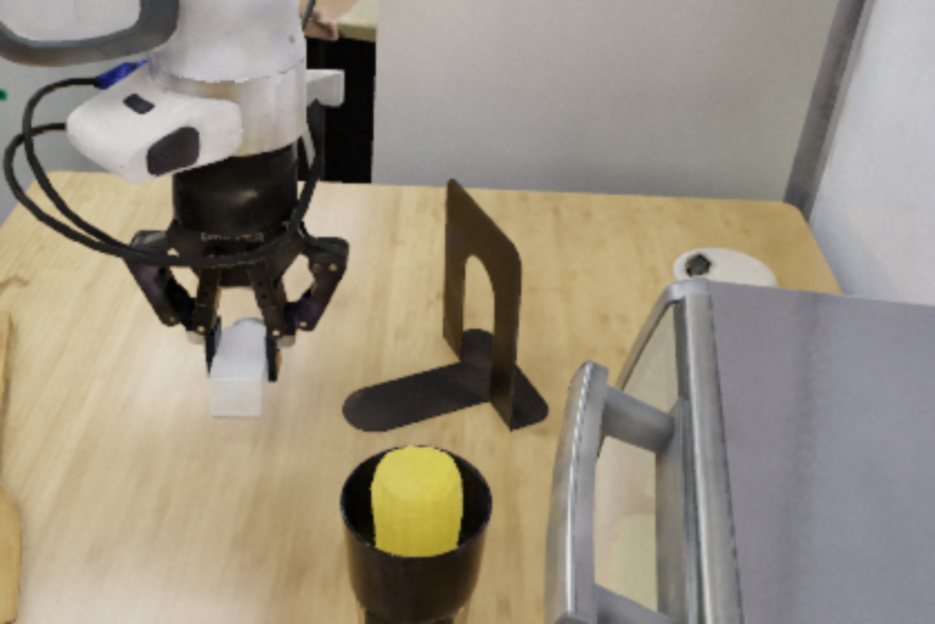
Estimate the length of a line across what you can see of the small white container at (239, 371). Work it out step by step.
True span ≈ 6.7 cm
Endpoints: (239, 319), (239, 417)
Apparent span = 417 − 319 = 98 px
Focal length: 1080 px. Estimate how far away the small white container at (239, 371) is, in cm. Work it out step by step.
Depth = focal length × true span ÷ apparent span = 1080 × 6.7 ÷ 98 = 73.8 cm
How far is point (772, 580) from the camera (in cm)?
36.7
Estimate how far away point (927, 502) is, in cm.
40.1
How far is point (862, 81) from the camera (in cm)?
100.9
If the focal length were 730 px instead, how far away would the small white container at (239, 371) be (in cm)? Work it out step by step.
Depth = focal length × true span ÷ apparent span = 730 × 6.7 ÷ 98 = 49.9 cm
